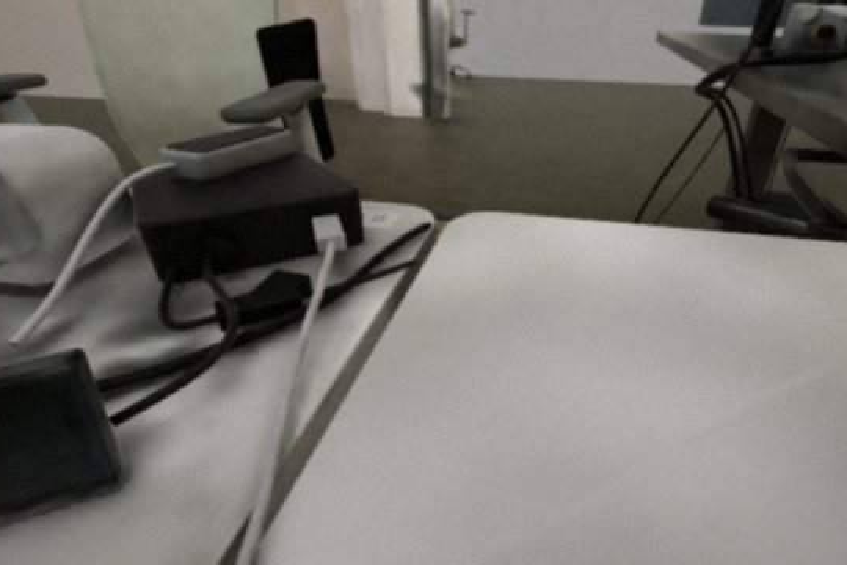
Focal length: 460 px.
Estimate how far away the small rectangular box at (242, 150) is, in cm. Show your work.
Real span ≈ 8.2 cm
Opposite edges: (175, 165), (293, 140)
Span in the image = sqrt((293 - 175)^2 + (165 - 140)^2) = 121 px
Depth = focal length * real span / span in the image = 460 * 8.2 / 121 = 31.2 cm
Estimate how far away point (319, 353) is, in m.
0.227
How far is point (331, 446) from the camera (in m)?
0.181
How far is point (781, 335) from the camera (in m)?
0.246
